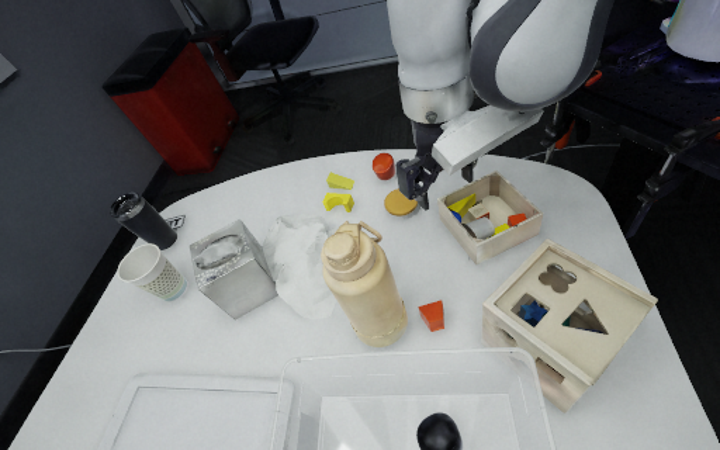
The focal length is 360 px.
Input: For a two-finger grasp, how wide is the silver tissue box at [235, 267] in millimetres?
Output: approximately 137mm
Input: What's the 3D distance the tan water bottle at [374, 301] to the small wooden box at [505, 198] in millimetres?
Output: approximately 386mm
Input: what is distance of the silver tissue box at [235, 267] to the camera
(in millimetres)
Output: approximately 624mm
